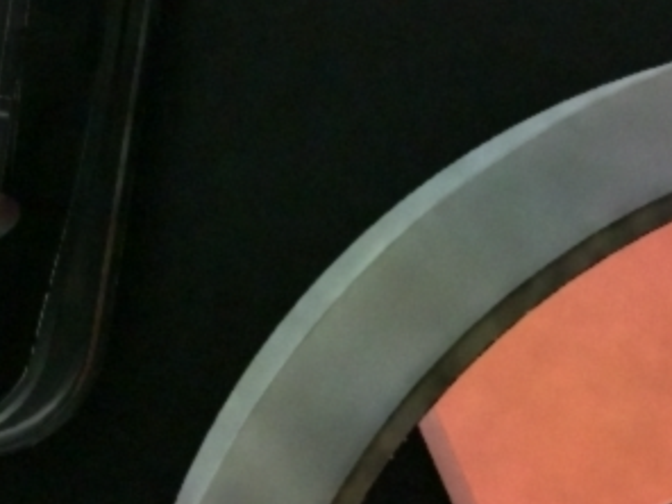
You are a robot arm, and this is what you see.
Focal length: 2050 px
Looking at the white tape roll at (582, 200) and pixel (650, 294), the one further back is pixel (650, 294).
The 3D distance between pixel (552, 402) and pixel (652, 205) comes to 5 inches.
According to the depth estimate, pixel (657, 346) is 9 inches from the camera.
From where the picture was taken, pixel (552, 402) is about 9 inches away.
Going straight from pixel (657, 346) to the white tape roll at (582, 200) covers 5 inches.
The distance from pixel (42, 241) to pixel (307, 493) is 6 inches.
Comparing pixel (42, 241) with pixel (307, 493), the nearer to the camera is pixel (307, 493).
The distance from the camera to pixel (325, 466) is 4 inches.
